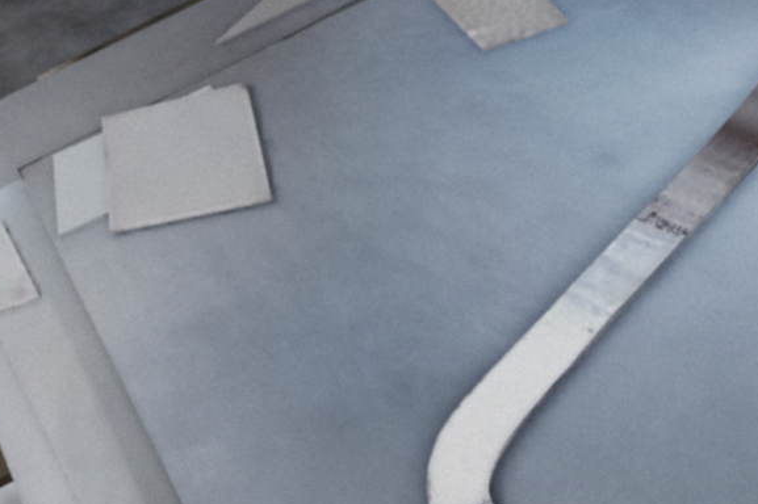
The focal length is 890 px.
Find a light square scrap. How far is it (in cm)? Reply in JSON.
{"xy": [196, 150], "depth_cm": 109.1}
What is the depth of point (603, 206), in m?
0.944
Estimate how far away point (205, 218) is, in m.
1.035
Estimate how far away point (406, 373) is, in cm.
87.0
